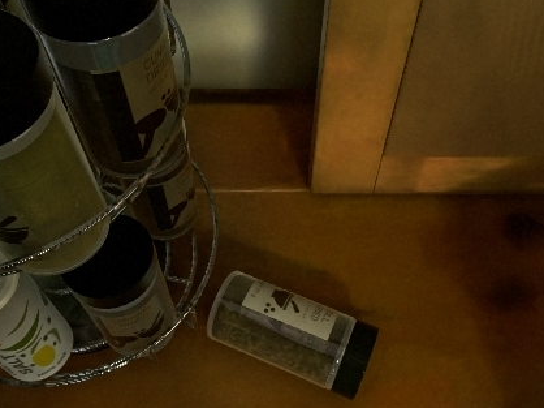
How far off is the wire spice rack at pixel (113,207) from the jar at pixel (117,85)?
Answer:
0.043 metres
For the wire spice rack at pixel (113,207) and point (421,18), which is farther from the camera?
Answer:
point (421,18)
Range to the jar at pixel (117,85)?
Answer:
0.195 metres
